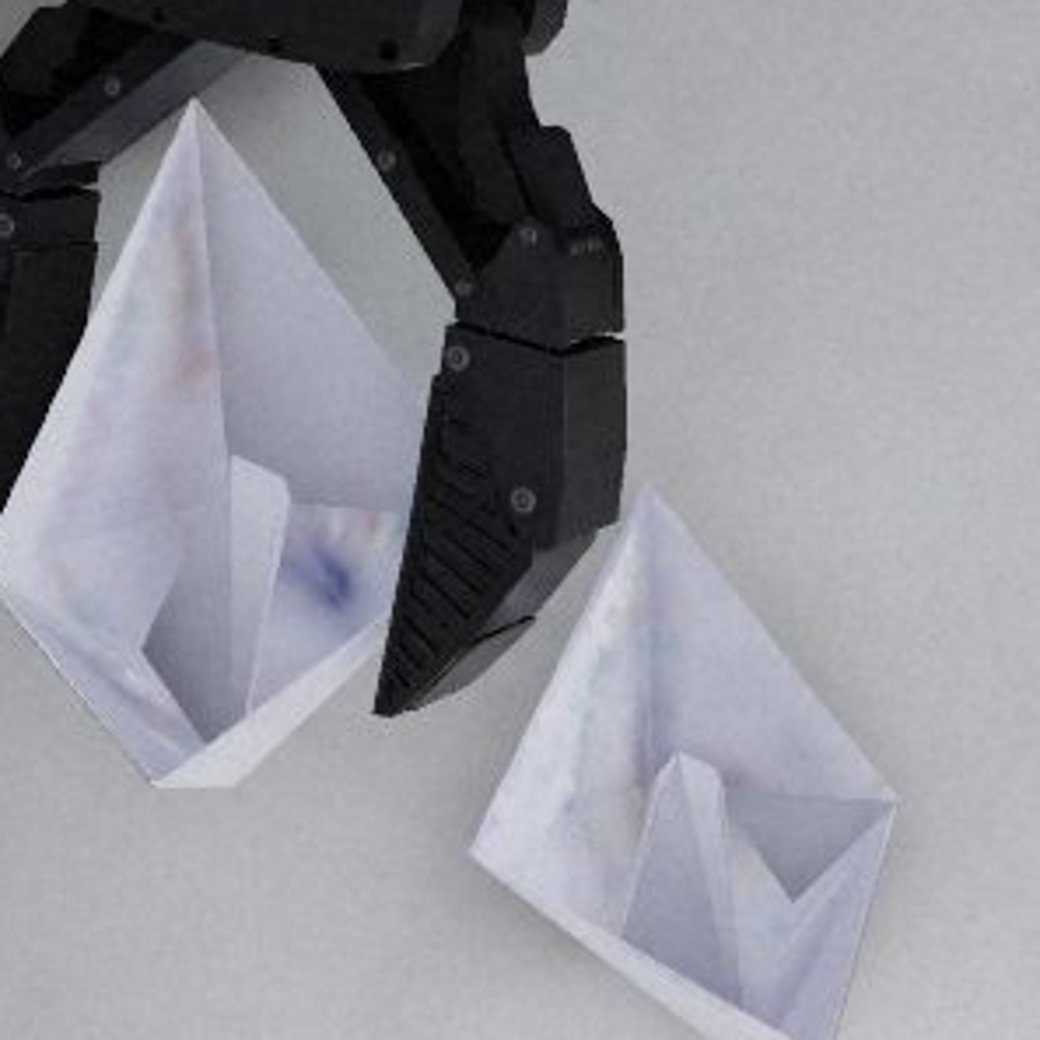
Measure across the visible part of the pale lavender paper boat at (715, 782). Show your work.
Actual size ≈ 7.9 cm
Edge pixels: (542, 700), (881, 862)
Size in pixels = sqrt((881 - 542)^2 + (862 - 700)^2) = 376 px
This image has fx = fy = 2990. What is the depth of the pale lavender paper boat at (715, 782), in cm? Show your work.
Distance from the camera = focal length * actual size / size in pixels = 2990 * 7.9 / 376 = 62.8 cm
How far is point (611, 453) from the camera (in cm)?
54.2
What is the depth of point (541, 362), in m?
0.525
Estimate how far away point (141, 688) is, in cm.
57.9
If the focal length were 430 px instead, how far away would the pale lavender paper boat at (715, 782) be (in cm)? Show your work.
Distance from the camera = focal length * actual size / size in pixels = 430 * 7.9 / 376 = 9.0 cm
